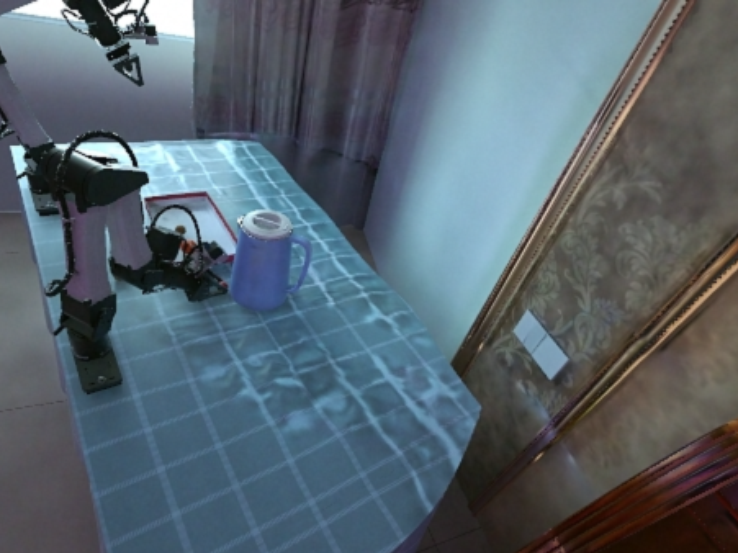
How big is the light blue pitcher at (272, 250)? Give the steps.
True size ≈ 25.2 cm
Endpoints: (265, 310), (278, 211)
Size in pixels = √((278 - 265)² + (310 - 211)²) = 100 px
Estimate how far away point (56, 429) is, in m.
1.379
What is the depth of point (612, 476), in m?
0.991
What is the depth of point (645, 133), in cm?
83.9
